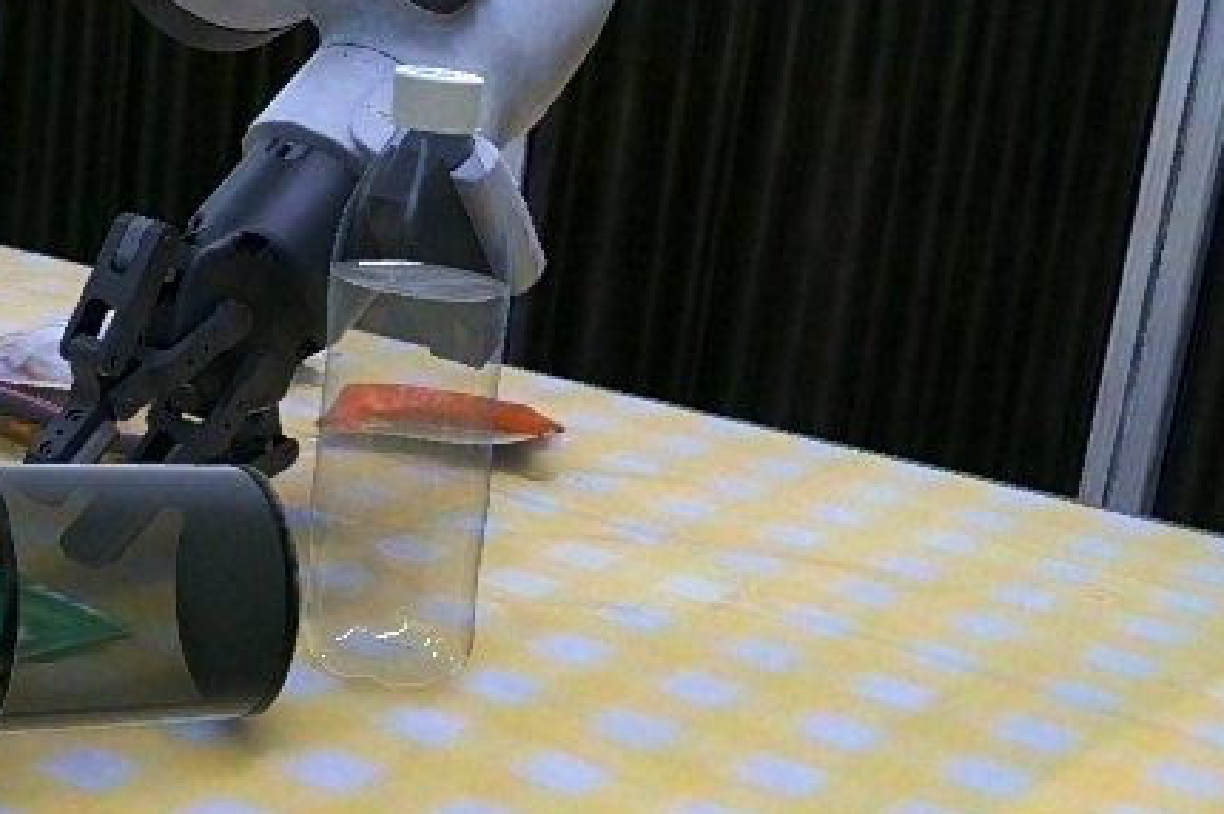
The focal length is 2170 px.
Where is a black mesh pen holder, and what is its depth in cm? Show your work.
Pixel: (64, 556)
Endpoints: (105, 464), (105, 725)
Size in the image = 725 − 464 = 261 px
Real size ≈ 8.0 cm
Depth = focal length × real size / size in the image = 2170 × 8.0 / 261 = 66.5 cm
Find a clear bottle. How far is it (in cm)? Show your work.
Pixel: (399, 570)
Endpoints: (380, 682), (435, 130)
Size in the image = √((435 − 380)² + (682 − 130)²) = 555 px
Real size ≈ 18.8 cm
Depth = focal length × real size / size in the image = 2170 × 18.8 / 555 = 73.5 cm
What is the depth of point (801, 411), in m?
1.530
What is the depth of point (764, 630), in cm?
86.1
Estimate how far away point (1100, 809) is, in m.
0.719
